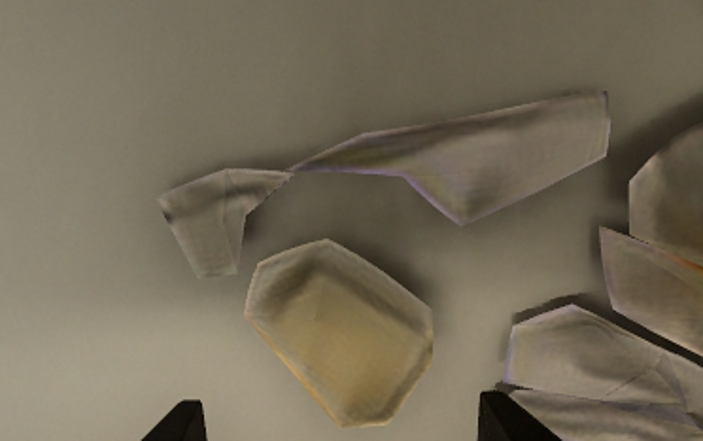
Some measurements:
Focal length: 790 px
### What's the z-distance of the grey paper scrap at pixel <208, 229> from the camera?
Around 4.7 inches.

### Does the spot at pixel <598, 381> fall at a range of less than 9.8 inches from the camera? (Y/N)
Y.

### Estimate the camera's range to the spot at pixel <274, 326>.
Around 5.2 inches.

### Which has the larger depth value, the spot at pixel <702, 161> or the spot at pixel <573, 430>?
The spot at pixel <573, 430>.

